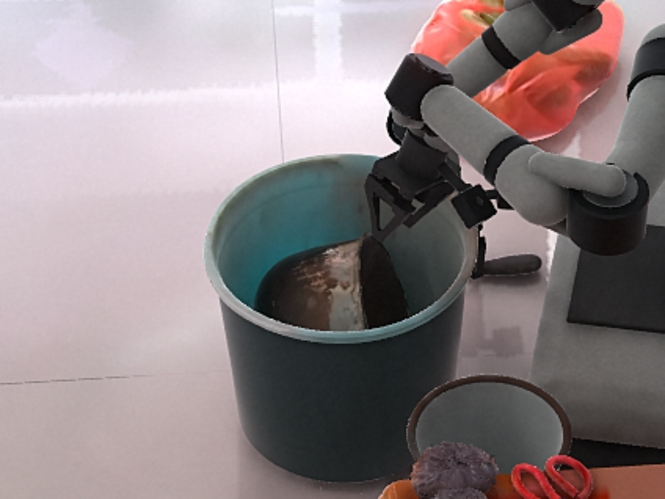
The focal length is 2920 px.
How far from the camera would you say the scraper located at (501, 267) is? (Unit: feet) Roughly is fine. It's roughly 13 ft from the lens.
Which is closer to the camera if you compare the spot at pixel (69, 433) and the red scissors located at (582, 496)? Should be the red scissors located at (582, 496).
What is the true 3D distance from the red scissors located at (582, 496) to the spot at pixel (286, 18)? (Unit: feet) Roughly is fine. Approximately 5 ft.
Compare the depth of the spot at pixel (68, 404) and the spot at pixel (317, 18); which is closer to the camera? the spot at pixel (68, 404)
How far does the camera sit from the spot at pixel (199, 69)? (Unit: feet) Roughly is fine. The camera is 15 ft from the spot at pixel (199, 69).
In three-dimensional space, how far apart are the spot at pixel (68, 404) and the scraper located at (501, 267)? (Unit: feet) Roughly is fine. Around 2 ft, point to point.
